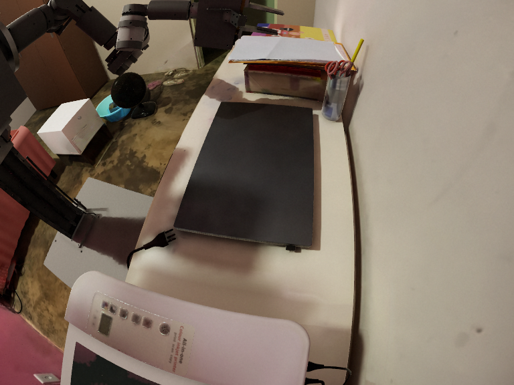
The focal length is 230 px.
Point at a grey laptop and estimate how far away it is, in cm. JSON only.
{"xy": [266, 186], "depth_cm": 42.1}
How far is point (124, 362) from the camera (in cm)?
16.7
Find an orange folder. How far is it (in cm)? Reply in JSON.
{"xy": [312, 63], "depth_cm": 49.7}
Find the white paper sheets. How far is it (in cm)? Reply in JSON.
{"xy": [276, 43], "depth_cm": 56.1}
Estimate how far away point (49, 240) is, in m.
1.12
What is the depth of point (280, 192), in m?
0.41
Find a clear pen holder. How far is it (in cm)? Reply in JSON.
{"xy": [332, 99], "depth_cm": 49.2}
